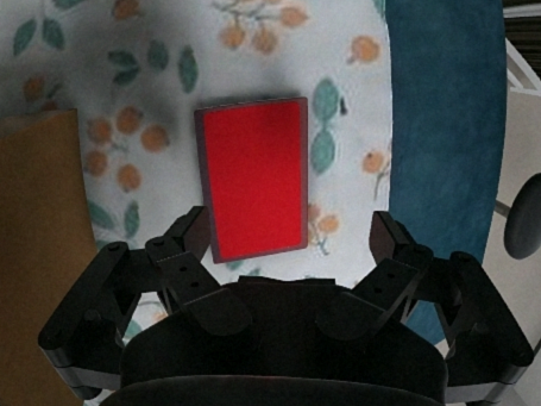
From the viewpoint of this photo, the spot at (21, 127) is 5.0 in away.
From the viewpoint of this photo, the spot at (367, 51) is 8.2 in away.
From the viewpoint of this photo, the stool at (519, 236) is 26.6 in away.
From the viewpoint of this photo, the red rectangular box at (272, 148) is 8.3 in away.
From the viewpoint of this photo, the spot at (134, 342) is 2.4 in away.
From the viewpoint of this photo, the spot at (293, 139) is 8.3 in away.
The depth at the spot at (195, 105) is 8.1 in.
